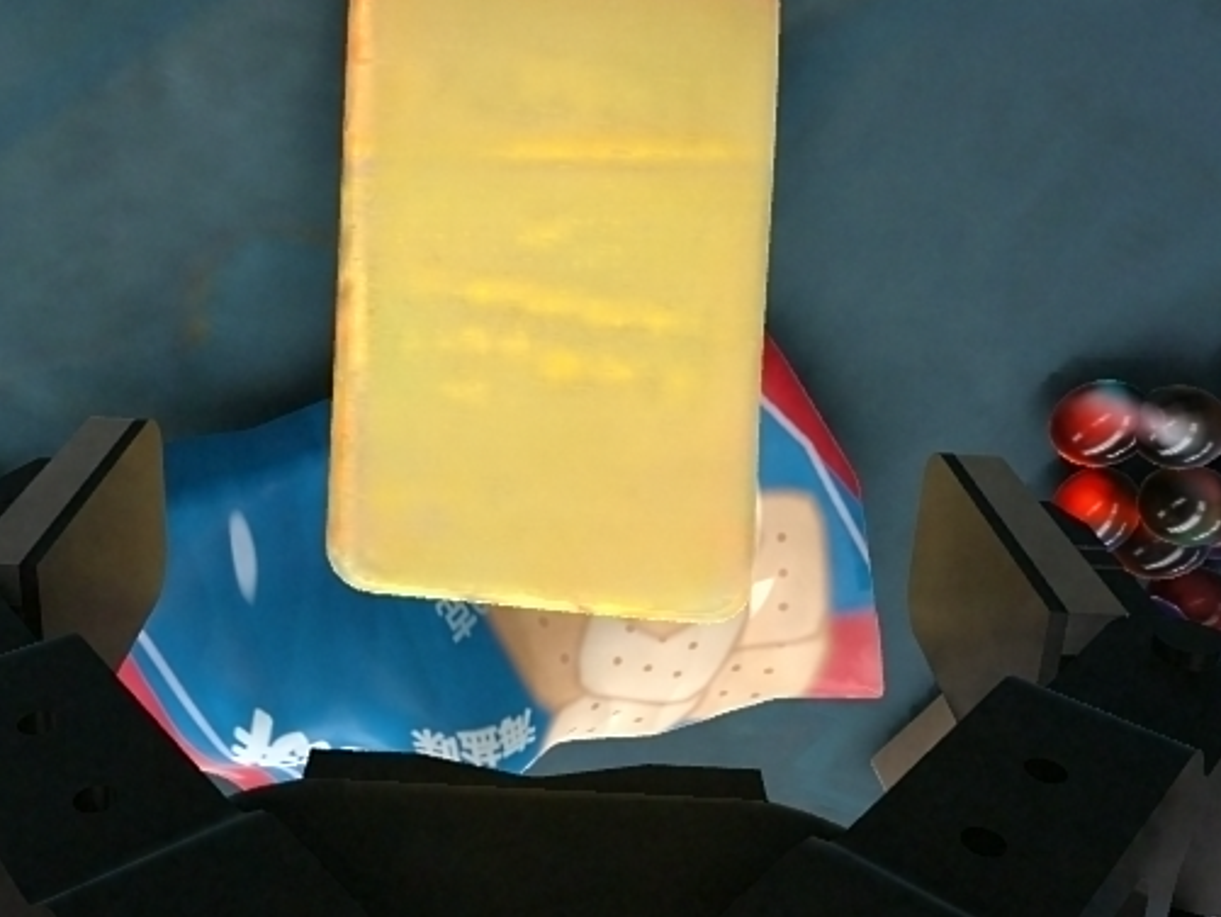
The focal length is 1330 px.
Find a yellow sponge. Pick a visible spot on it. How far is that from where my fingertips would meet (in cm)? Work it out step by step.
Where the fingertips would meet: pixel (537, 491), depth: about 15.6 cm
Yellow sponge: pixel (521, 402), depth: about 21.6 cm
Ahead = object depth - fingertip depth = 21.6 - 15.6 = 6.0 cm
Right of the fingertips: about -0.1 cm
Down from the fingertips: about -0.8 cm
Distance = sqrt(ahead^2 + right^2 + down^2) = sqrt(6.0^2 + (-0.1)^2 + (-0.8)^2) = 6.1 cm
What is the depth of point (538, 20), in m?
0.208
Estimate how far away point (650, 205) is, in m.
0.212
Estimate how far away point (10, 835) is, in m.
0.072
